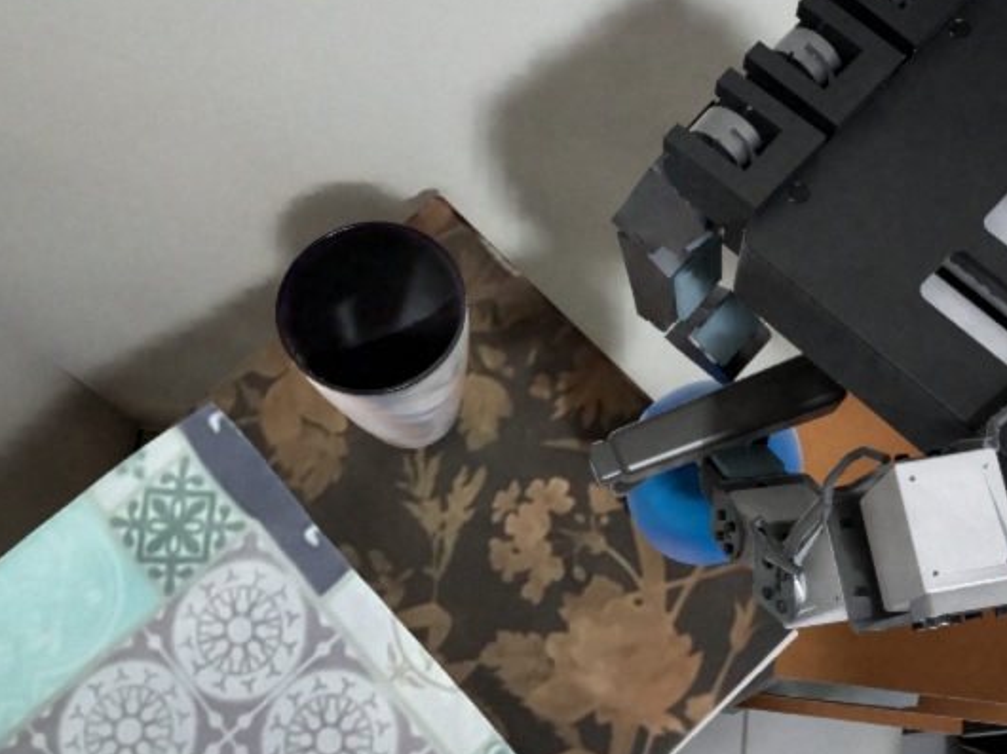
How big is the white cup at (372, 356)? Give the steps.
Real size ≈ 11.0 cm
Endpoints: (372, 220), (372, 434)
Size in the image = 434 − 220 = 214 px
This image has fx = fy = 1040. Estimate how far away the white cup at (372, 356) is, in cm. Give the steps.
Depth = focal length × real size ÷ size in the image = 1040 × 11.0 ÷ 214 = 53.5 cm
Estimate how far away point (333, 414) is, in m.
0.616
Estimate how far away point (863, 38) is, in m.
0.267
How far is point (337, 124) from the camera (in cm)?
65.9
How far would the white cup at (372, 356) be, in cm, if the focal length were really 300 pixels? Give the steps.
Depth = focal length × real size ÷ size in the image = 300 × 11.0 ÷ 214 = 15.4 cm
